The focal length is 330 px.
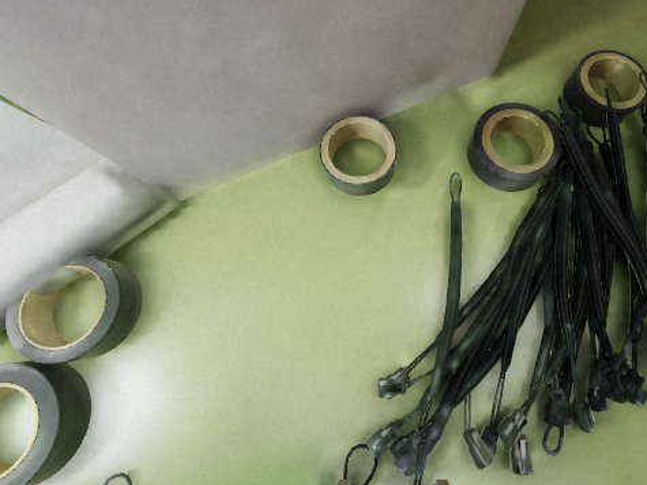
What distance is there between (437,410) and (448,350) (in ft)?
0.098

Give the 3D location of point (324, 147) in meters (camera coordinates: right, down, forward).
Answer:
(0.007, -0.056, 0.196)

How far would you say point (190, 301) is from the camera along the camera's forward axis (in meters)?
0.207

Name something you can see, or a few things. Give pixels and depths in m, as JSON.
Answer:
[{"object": "tape roll", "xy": [121, 311], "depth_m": 0.197}]

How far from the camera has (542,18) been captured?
0.692 feet

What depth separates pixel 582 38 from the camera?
201 mm

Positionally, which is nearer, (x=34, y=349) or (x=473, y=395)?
(x=473, y=395)

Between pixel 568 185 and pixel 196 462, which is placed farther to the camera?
pixel 196 462

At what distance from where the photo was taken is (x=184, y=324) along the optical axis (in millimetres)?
204

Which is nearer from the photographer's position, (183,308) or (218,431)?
(218,431)

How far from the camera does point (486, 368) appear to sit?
0.157m

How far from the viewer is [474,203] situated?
18.8 cm

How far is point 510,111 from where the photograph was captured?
17.9 cm

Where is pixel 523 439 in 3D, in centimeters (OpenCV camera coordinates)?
(10.4, 10.0, 14.7)

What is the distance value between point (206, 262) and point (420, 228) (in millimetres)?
127

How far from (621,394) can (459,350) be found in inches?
3.26

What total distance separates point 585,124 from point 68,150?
12.94 inches

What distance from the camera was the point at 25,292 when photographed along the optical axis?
205mm
